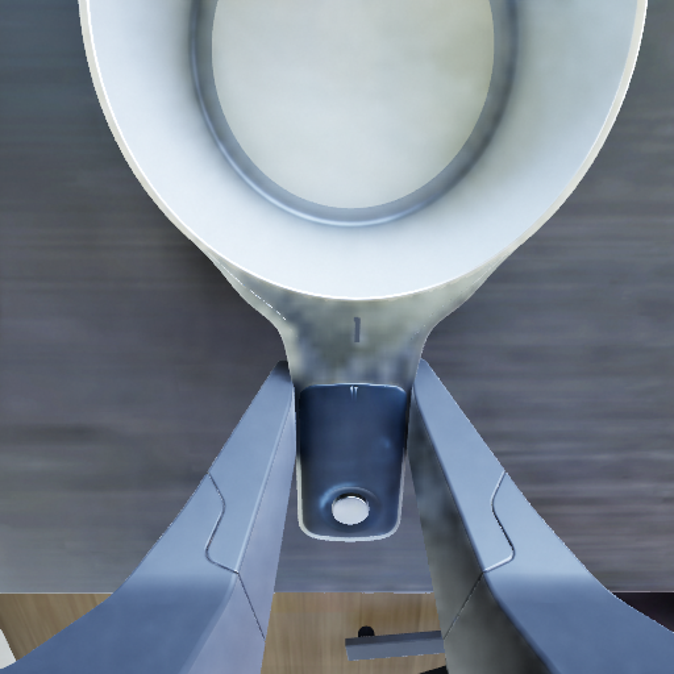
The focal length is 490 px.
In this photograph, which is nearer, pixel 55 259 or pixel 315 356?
pixel 315 356

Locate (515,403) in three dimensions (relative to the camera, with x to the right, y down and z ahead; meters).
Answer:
(0.065, 0.024, 0.180)

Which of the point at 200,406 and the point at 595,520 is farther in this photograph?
the point at 595,520

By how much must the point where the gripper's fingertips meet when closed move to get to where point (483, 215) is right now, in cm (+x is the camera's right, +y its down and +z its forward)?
(3.0, -3.5, -1.1)

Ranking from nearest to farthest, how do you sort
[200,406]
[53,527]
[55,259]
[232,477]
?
[232,477] → [55,259] → [200,406] → [53,527]

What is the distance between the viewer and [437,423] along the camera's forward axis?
94 millimetres

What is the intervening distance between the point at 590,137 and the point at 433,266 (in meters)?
0.035

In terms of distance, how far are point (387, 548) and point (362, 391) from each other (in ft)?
0.450

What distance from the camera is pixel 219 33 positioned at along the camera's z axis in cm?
11.4

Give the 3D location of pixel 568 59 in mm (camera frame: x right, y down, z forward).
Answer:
(44, -53, 94)

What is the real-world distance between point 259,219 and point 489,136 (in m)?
0.061

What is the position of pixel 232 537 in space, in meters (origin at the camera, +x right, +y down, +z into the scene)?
(-0.016, 0.030, 0.074)

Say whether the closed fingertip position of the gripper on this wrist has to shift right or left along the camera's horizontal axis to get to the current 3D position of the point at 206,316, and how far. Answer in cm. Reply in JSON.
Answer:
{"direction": "left", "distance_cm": 4.5}

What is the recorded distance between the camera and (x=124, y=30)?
85 millimetres

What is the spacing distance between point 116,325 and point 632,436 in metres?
0.192

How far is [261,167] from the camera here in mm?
127

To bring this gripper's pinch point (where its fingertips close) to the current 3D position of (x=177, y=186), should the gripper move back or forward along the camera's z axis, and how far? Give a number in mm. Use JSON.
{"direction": "back", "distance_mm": 23}

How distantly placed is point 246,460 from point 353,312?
0.034 metres

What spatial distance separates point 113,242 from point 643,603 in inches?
12.06

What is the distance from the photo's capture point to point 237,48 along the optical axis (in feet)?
0.378

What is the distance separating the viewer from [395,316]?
0.096 metres

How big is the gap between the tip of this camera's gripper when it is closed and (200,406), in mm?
82

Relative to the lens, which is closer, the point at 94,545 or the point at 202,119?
the point at 202,119

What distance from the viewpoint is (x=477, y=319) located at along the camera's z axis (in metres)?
0.164

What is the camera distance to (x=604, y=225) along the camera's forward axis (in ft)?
0.495

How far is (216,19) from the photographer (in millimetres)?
113

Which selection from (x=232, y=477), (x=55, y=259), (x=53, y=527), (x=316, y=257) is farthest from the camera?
(x=53, y=527)
